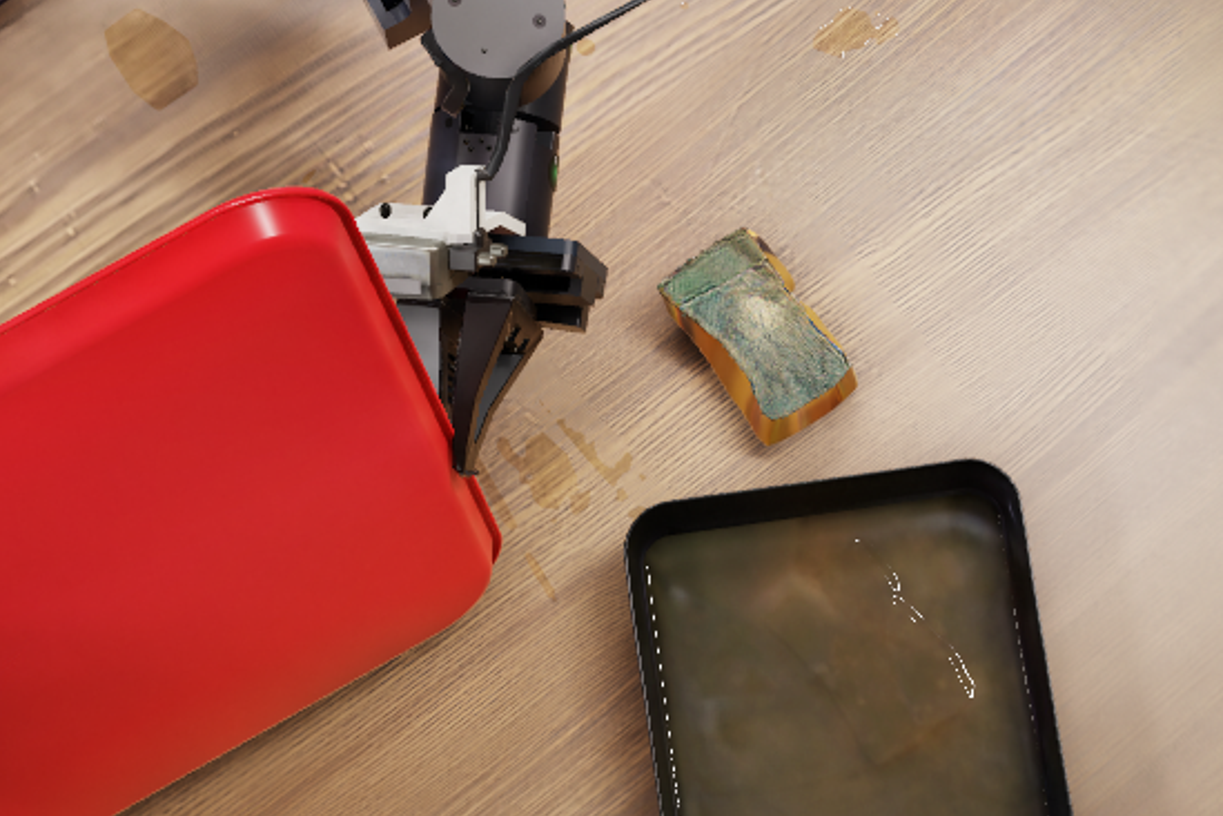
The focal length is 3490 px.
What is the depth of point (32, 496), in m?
1.35
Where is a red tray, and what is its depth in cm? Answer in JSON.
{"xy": [248, 558], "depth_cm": 147.9}
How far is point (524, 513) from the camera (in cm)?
165.9
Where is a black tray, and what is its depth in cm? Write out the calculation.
Location: (840, 683)
Edge pixels: (655, 775), (1057, 717)
Span in the image = √((1057 - 655)² + (775 - 717)²) = 406 px
True span ≈ 18.5 cm
Distance = focal length × true span / span in the image = 3490 × 18.5 / 406 = 159.0 cm
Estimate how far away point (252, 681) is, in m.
1.57
